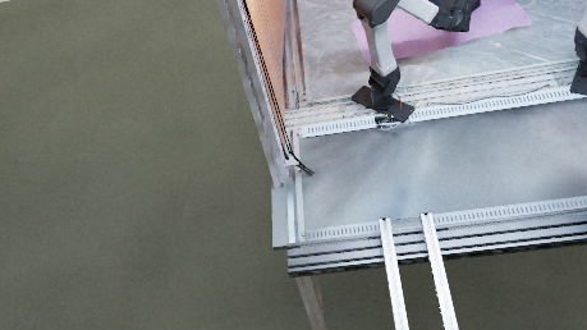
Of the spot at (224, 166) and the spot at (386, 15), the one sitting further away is the spot at (224, 166).
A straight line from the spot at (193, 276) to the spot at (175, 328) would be 0.23 m long.
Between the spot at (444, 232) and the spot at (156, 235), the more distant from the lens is the spot at (156, 235).
